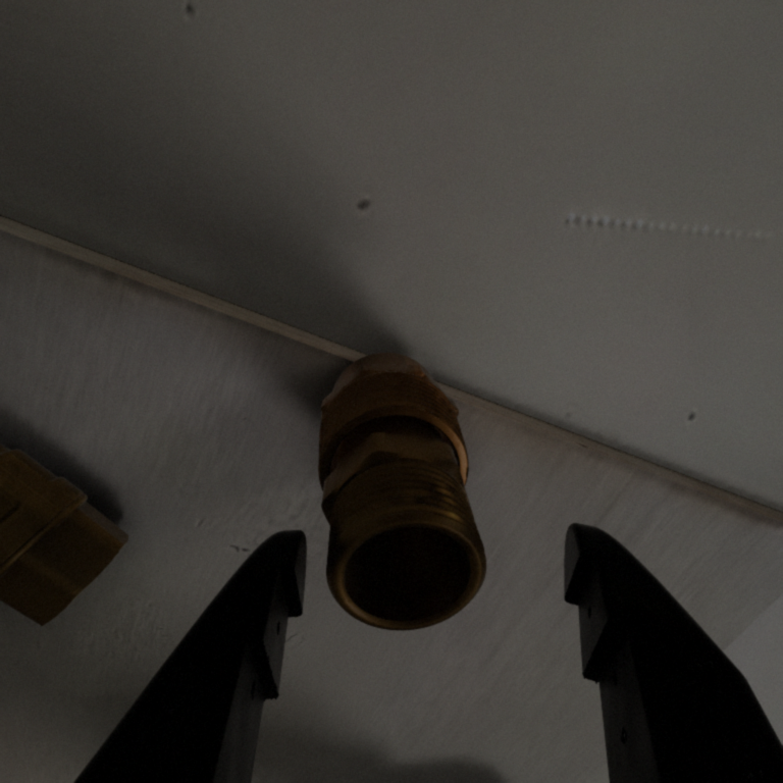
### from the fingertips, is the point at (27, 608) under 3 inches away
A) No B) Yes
A)

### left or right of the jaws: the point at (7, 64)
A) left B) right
A)

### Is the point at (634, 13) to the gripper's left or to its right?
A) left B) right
B)

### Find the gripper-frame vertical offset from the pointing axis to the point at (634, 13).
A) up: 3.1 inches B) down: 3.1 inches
A)

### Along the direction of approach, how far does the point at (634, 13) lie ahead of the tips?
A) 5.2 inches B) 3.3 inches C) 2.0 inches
B)

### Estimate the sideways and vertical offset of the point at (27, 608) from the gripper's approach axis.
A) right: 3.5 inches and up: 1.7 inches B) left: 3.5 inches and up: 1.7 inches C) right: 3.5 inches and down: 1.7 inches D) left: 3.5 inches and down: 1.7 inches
D)

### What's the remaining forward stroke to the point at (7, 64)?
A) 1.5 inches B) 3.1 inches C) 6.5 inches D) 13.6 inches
B)

